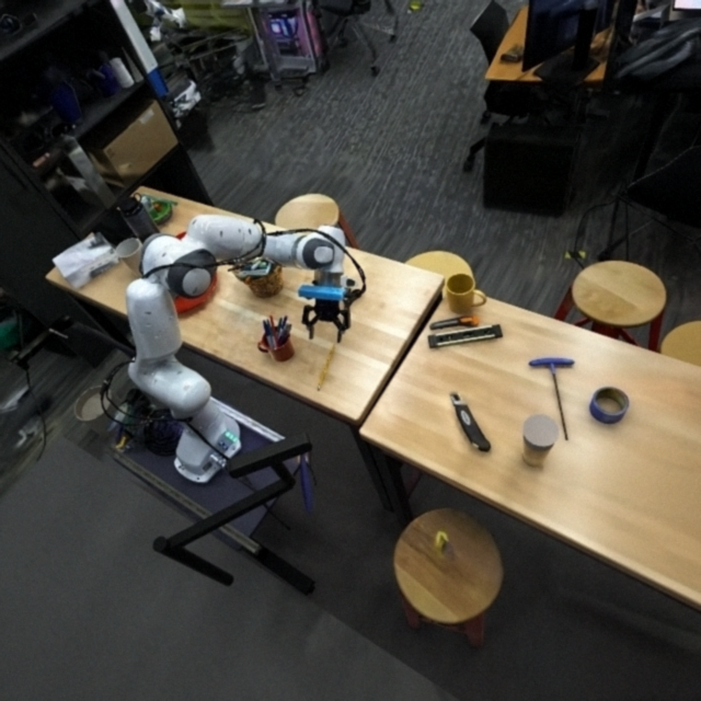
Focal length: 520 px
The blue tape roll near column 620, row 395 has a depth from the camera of 1.35 metres.
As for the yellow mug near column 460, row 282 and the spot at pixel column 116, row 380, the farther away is the spot at pixel column 116, row 380.
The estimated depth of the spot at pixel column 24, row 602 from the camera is 2.34 metres.
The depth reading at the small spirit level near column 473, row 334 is 1.56 metres.
